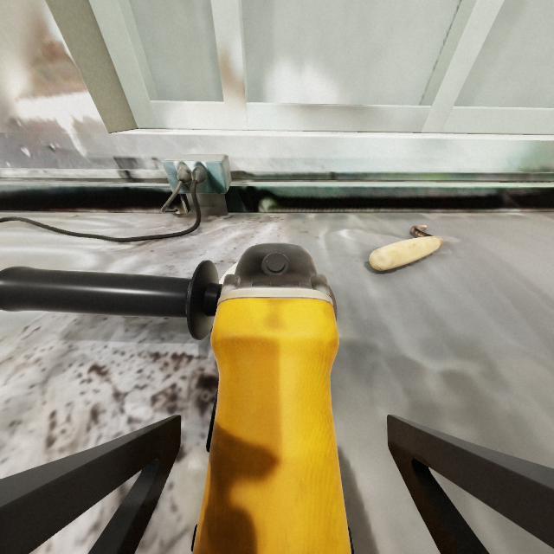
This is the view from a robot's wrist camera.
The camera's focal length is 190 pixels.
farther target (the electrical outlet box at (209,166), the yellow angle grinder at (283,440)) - the electrical outlet box
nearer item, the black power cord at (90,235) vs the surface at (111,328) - the surface at (111,328)
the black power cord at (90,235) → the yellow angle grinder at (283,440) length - 411 mm
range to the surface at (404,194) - 376 mm
